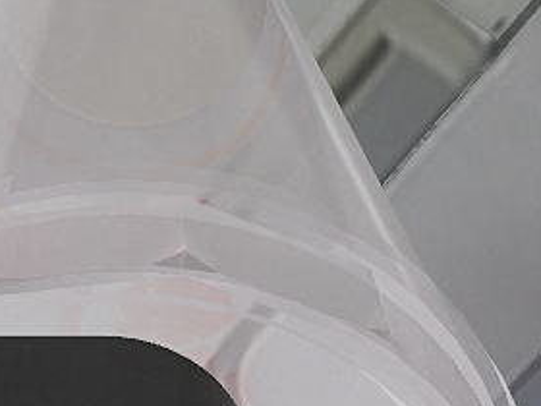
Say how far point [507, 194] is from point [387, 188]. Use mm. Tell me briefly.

Point [387, 188] lies at a distance from point [507, 194] of about 27mm.

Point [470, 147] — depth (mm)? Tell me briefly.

The z-distance from the camera to point [470, 147] is 331mm.

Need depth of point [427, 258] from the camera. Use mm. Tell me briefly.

Along the camera's viewing axis, point [427, 258] is 342mm out.

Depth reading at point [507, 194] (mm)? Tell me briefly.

The distance from the camera to point [507, 194] is 337mm.

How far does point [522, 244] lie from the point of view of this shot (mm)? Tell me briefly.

Relative to the camera, point [522, 244] sits at a depth of 343mm.

